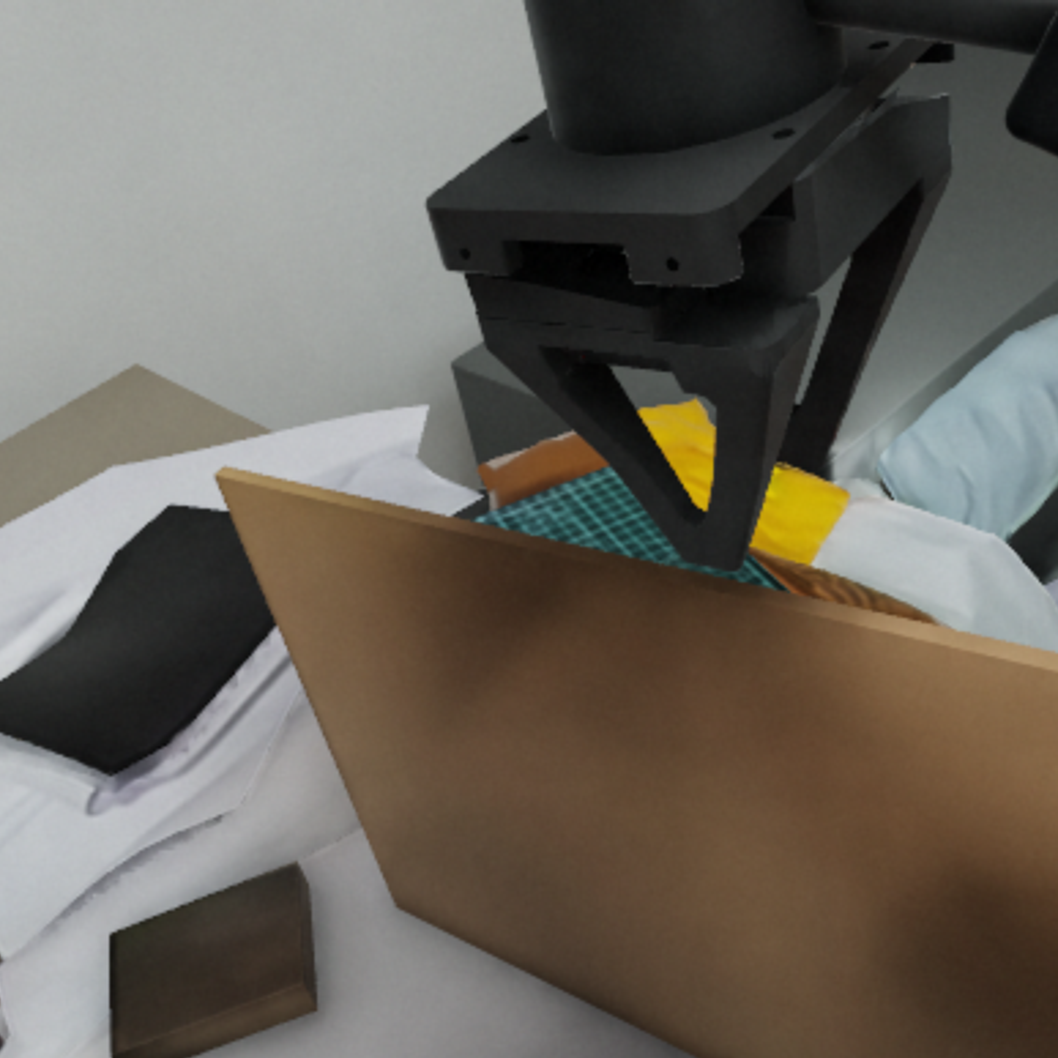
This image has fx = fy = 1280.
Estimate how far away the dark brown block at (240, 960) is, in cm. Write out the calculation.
Real size: about 9.5 cm
Edges: (109, 1009), (311, 934)
Size in the image = sqrt((311 - 109)^2 + (1009 - 934)^2) = 215 px
Distance from the camera = focal length * real size / size in the image = 1280 * 9.5 / 215 = 56.6 cm
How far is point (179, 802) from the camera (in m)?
0.649
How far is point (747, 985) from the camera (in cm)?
44.9
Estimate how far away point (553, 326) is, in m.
0.250
